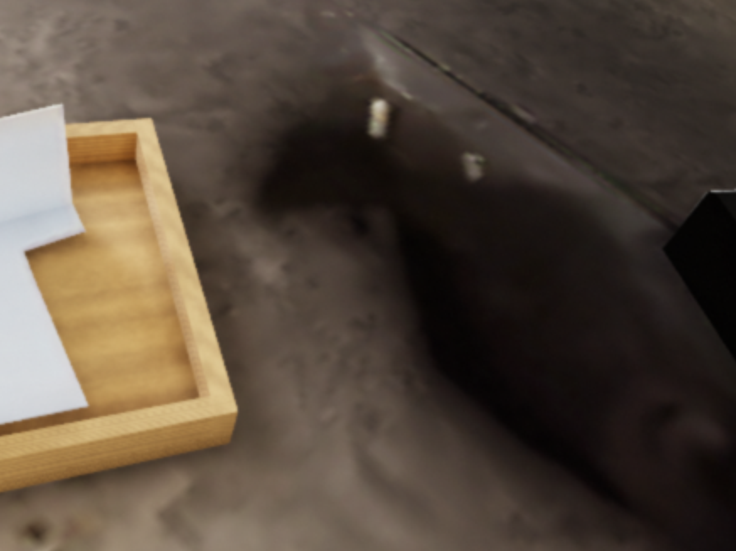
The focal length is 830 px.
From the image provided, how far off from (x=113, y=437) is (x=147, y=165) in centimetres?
12.6

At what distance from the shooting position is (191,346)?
0.31 meters

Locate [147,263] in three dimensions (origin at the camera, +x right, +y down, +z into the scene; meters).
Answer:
(-0.092, -0.005, 0.341)

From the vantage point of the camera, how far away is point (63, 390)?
0.971 ft

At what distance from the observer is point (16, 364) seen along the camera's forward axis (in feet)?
0.97

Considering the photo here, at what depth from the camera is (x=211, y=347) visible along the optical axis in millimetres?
305

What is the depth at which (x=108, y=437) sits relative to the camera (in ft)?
0.90

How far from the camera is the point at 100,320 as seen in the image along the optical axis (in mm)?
319

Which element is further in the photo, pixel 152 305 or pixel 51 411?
pixel 152 305

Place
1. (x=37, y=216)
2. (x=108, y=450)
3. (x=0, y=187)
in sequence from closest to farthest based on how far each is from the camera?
(x=108, y=450) → (x=0, y=187) → (x=37, y=216)

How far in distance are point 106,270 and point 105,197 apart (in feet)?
0.13

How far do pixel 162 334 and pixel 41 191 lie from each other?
0.07 meters

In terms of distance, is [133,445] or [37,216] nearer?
[133,445]

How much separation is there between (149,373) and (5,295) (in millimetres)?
64

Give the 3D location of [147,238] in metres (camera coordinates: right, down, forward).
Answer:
(-0.094, -0.016, 0.348)

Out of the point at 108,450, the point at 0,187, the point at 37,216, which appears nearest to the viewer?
the point at 108,450

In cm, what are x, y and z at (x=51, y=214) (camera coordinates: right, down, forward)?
(-13.1, -2.5, 33.5)

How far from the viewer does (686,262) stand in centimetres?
42.6

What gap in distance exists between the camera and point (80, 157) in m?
0.36

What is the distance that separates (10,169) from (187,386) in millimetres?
105

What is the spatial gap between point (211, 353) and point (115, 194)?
10.0cm

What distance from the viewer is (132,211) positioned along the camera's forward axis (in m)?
0.35
